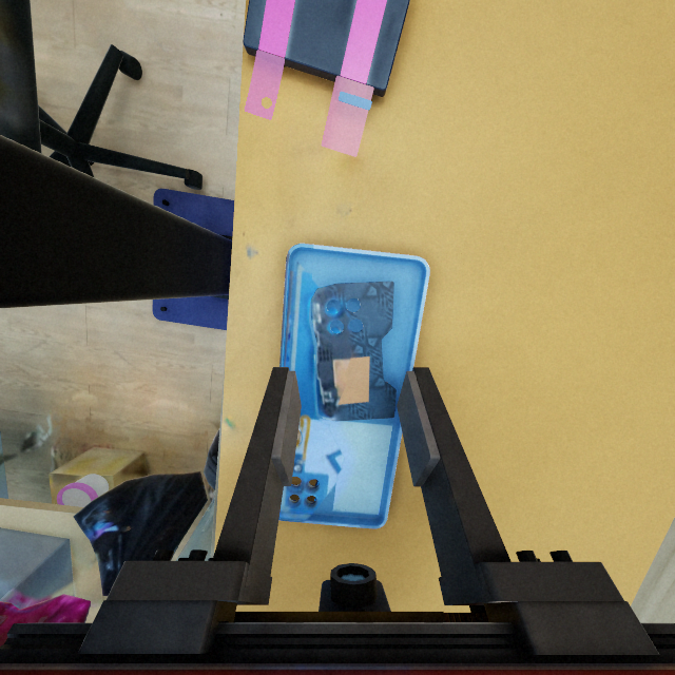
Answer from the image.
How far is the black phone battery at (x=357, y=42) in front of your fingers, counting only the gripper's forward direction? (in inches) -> 3.7 inches
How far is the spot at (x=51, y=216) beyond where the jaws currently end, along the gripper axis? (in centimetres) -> 22.1 centimetres
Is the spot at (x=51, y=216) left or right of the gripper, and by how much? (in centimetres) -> 32.0 centimetres to the left
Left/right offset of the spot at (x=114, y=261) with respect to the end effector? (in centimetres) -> 32.6 centimetres to the left
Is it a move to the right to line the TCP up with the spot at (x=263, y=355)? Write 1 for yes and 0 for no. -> 0
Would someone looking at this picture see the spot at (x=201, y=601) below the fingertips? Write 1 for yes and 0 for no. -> 1
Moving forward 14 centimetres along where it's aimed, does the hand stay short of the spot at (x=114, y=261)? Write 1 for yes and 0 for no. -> 1
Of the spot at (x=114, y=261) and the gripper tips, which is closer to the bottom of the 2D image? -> the gripper tips
